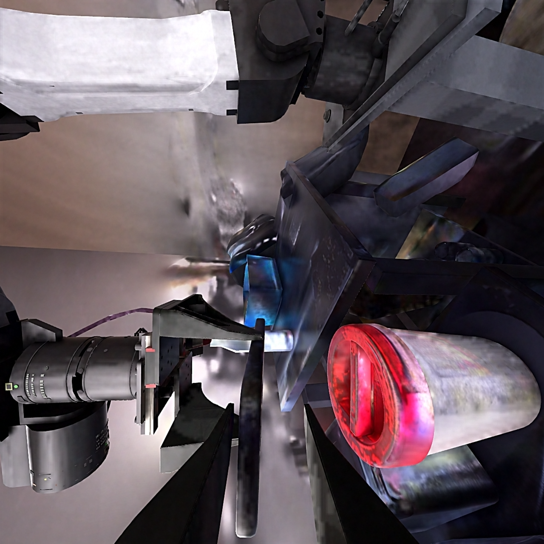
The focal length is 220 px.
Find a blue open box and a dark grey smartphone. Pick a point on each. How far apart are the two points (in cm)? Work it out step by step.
Blue open box: at (262, 295), depth ≈ 73.1 cm
Dark grey smartphone: at (253, 383), depth ≈ 11.4 cm
Difference across the image ≈ 3.0 cm
Depth difference = 73.1 − 11.4 = 61.7 cm
Total distance = √(difference across the image² + depth difference²) = √(3.0² + 61.7²) = 61.8 cm
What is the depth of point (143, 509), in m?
0.07
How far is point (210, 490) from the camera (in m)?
0.09
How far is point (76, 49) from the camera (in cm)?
17.0
